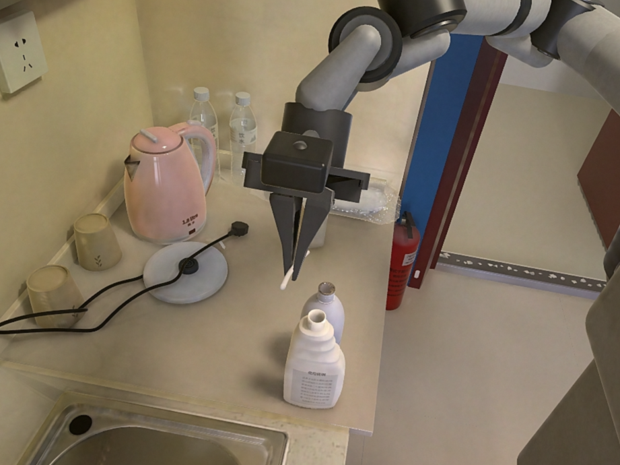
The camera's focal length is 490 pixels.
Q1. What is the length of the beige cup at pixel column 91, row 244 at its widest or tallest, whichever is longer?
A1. 4.4 in

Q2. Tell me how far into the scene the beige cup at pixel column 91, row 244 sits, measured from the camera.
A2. 35.4 in

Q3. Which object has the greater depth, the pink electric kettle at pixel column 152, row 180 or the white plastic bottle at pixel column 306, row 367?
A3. the pink electric kettle

